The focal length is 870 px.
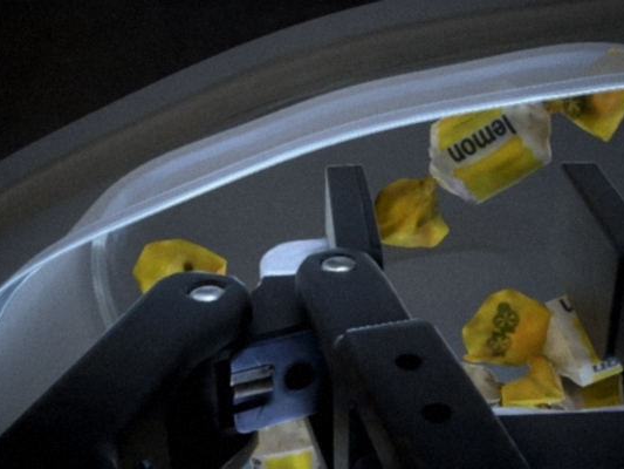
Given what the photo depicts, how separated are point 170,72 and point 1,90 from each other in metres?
0.03

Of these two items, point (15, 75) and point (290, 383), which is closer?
point (290, 383)

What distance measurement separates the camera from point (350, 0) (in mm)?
156

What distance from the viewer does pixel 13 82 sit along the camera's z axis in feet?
0.53

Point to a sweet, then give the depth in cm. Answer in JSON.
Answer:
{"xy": [509, 339], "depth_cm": 17.9}

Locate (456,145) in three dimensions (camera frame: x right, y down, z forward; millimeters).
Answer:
(26, -16, 156)

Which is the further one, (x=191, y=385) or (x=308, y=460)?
(x=308, y=460)

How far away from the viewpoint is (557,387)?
0.17 metres

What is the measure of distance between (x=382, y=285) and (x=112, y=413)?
4.0 centimetres

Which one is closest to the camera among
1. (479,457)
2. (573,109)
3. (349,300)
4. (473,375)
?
(479,457)

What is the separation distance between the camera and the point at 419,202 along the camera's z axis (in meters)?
0.17

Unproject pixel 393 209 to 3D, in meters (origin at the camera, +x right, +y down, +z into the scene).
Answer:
(0.015, -0.005, 0.163)

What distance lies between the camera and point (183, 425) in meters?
0.12

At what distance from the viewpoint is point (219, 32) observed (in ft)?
0.52

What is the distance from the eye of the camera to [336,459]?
11.1 cm

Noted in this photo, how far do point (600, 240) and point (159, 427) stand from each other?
3.08 inches

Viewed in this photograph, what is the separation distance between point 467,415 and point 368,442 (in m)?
0.02

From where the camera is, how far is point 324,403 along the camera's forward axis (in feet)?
0.41
